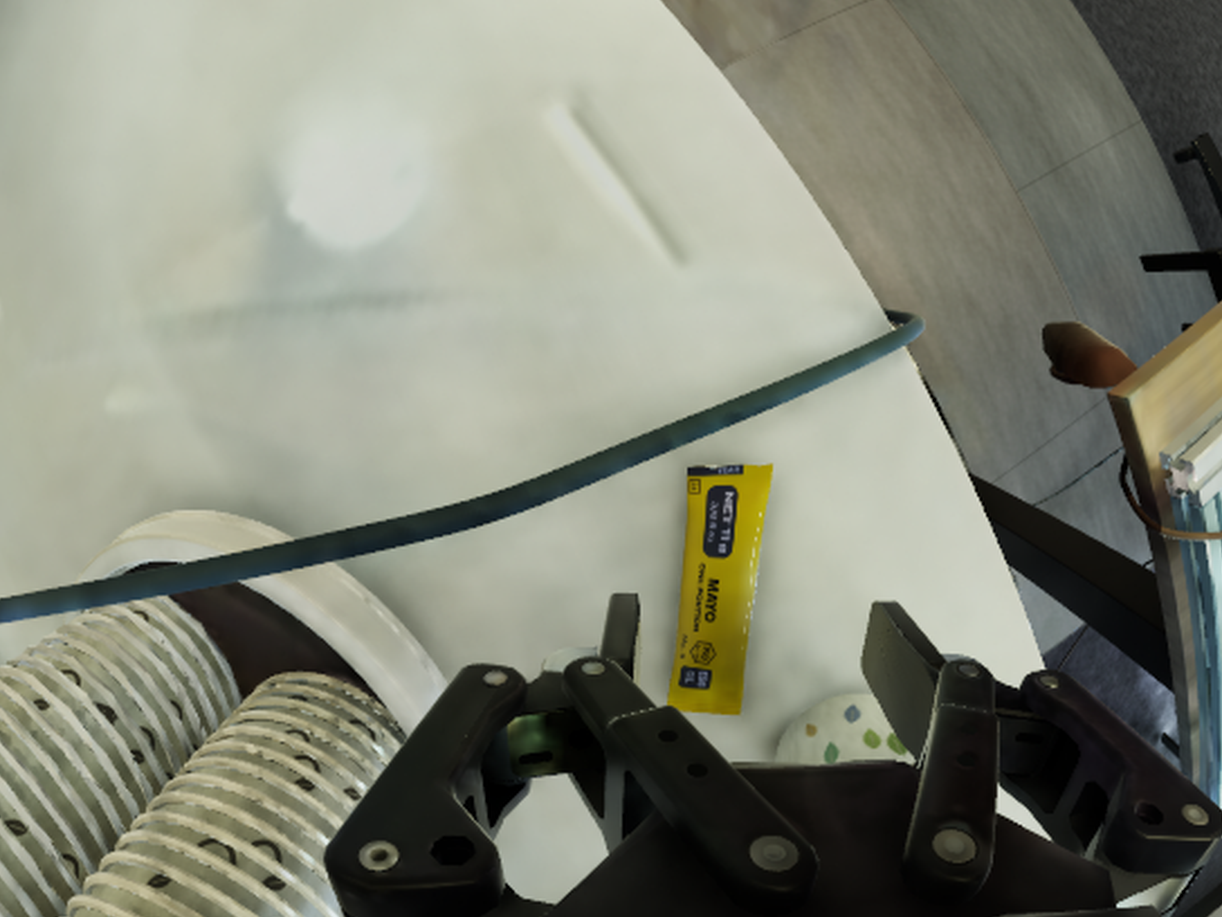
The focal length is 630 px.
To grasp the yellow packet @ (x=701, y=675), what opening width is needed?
Roughly 26 millimeters.

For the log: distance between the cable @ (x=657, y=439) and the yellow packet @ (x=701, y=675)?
Roughly 120 millimeters.

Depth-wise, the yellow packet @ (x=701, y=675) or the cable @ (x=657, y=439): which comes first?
The cable.

